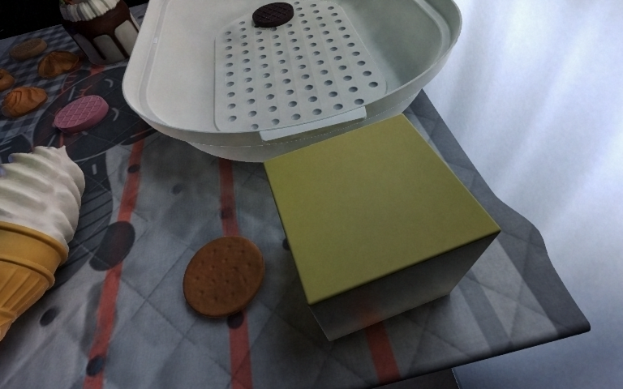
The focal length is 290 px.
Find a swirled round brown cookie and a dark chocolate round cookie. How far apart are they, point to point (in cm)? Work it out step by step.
Swirled round brown cookie: at (27, 100), depth ≈ 28.1 cm
Dark chocolate round cookie: at (263, 19), depth ≈ 30.5 cm
Gap in the image plane ≈ 24.2 cm
Depth gap = 30.5 − 28.1 = 2.4 cm
Straight-line distance = √(gap in the image plane² + depth gap²) = √(24.2² + 2.4²) = 24.3 cm
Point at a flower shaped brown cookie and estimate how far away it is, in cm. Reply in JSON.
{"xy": [62, 60], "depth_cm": 32.1}
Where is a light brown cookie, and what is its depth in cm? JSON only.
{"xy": [32, 45], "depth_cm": 36.2}
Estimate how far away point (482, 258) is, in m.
0.14
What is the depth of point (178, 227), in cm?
17.9
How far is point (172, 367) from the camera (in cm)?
13.4
